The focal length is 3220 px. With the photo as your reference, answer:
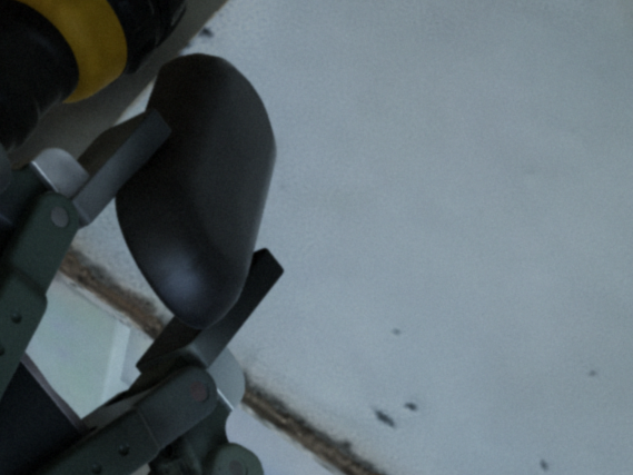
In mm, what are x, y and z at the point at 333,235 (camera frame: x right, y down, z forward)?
(4, -1, 856)

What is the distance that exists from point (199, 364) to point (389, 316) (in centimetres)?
13.7

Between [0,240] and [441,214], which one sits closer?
[0,240]

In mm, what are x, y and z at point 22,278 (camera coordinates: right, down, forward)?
(-62, 9, 681)

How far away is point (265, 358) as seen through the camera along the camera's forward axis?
2.734 ft

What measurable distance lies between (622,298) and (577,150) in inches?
1.86

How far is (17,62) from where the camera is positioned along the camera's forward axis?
1.103 m

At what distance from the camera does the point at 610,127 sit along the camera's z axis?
88.8 centimetres

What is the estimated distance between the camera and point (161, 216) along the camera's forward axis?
703mm

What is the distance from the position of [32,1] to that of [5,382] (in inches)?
18.04

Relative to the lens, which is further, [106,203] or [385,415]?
[385,415]

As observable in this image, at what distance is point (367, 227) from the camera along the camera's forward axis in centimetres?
85.9

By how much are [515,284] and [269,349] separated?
2.79 inches

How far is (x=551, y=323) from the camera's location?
0.852m

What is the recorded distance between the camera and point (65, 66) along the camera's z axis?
1.116 metres

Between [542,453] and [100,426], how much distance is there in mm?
177

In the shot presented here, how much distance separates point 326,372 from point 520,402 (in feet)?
0.168

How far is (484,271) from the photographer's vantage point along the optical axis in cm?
85.7

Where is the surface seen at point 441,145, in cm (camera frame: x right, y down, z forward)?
(3.4, -2.5, 87.6)

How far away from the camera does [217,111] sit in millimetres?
758
